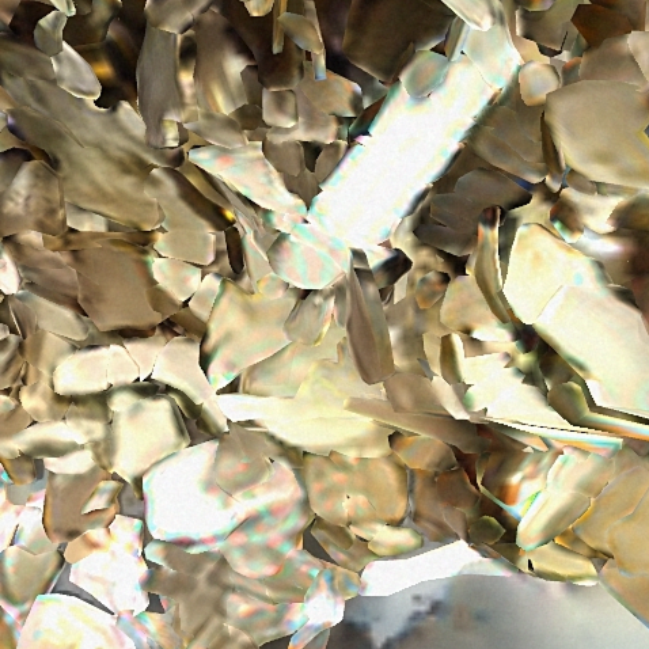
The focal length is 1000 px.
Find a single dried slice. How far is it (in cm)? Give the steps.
Position in the image: (109, 573)
Edge pixels: (85, 556), (149, 603)
Span in the image = √((149 − 85)² + (603 − 556)²) = 79 px
Physical span ≈ 2.0 cm
Depth = focal length × physical span ÷ span in the image = 1000 × 2.0 ÷ 79 = 25.3 cm
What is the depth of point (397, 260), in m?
0.186
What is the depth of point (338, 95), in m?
0.178
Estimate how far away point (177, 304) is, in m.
0.222
